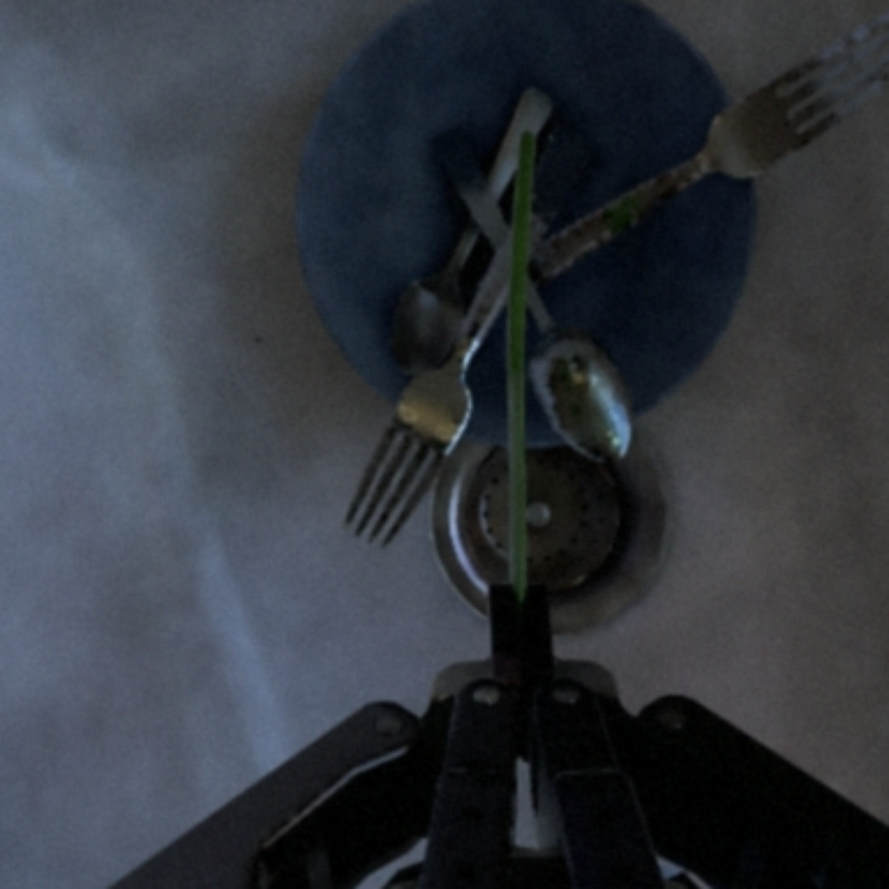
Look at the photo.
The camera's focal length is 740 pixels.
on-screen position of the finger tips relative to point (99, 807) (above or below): Above
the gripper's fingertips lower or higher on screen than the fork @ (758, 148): Lower
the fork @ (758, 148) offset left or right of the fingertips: Right by 9 centimetres
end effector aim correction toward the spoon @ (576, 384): Right by 3 centimetres, then up by 3 centimetres
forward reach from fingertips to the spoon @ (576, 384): 11 centimetres
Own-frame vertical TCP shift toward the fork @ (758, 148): Up
